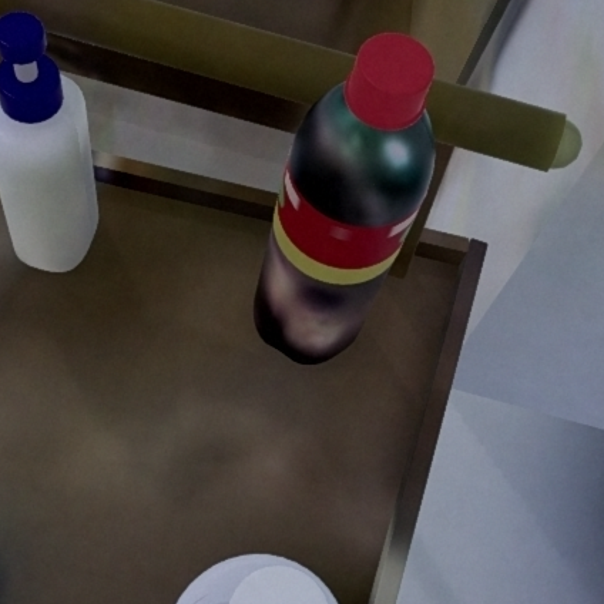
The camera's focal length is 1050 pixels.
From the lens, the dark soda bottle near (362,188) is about 427 mm away.
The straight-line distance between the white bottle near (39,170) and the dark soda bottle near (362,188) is 167 mm.
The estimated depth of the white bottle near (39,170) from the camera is 499 mm.
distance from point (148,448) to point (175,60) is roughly 200 mm
